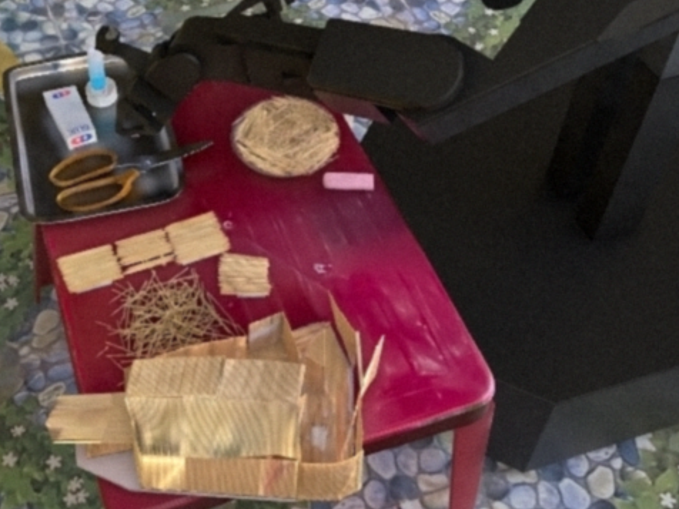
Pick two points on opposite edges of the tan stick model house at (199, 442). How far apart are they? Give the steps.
Real size ≈ 29.7 cm
Edge pixels: (102, 478), (370, 381)
Size in pixels = √((370 − 102)² + (478 − 381)²) = 285 px
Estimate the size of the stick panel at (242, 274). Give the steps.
Real size ≈ 6.1 cm
Edge pixels: (218, 272), (268, 278)
Size in pixels = √((268 − 218)² + (278 − 272)²) = 50 px
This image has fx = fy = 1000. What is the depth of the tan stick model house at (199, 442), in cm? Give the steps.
Distance = focal length × real size / size in pixels = 1000 × 29.7 / 285 = 104.2 cm
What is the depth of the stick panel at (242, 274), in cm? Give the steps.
Distance = focal length × real size / size in pixels = 1000 × 6.1 / 50 = 122.0 cm
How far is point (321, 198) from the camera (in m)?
1.312
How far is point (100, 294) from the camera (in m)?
1.213
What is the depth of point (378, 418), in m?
1.091
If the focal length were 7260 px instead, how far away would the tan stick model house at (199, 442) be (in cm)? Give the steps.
Distance = focal length × real size / size in pixels = 7260 × 29.7 / 285 = 756.6 cm
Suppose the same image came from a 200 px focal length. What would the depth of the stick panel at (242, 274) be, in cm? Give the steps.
Distance = focal length × real size / size in pixels = 200 × 6.1 / 50 = 24.4 cm
